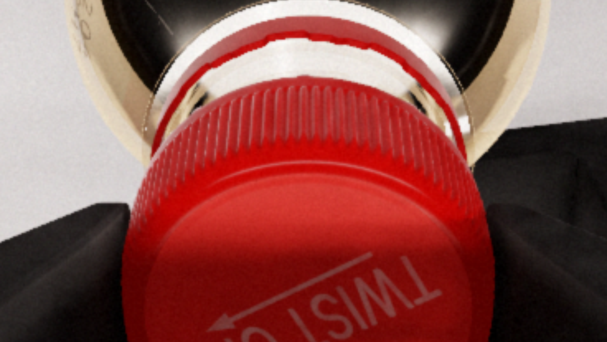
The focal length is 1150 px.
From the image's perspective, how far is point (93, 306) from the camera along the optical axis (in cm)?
7.6

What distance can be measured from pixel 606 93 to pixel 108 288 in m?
0.203

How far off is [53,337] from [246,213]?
2.1 centimetres

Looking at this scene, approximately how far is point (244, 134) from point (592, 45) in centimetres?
19.0

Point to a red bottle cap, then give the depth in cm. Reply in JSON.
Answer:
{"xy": [304, 280], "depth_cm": 8.6}

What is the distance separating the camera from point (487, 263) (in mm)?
86

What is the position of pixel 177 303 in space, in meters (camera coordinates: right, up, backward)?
(-0.010, -0.010, -0.087)

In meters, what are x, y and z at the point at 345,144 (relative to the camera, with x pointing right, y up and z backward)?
(0.003, 0.002, -0.082)

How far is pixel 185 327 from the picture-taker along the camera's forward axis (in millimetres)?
88

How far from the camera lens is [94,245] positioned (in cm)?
7.6

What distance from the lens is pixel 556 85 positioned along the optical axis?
0.264m

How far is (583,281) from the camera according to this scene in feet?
0.205

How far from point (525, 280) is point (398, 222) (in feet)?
0.038

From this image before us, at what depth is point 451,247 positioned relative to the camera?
8.4cm

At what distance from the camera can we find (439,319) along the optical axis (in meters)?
0.087
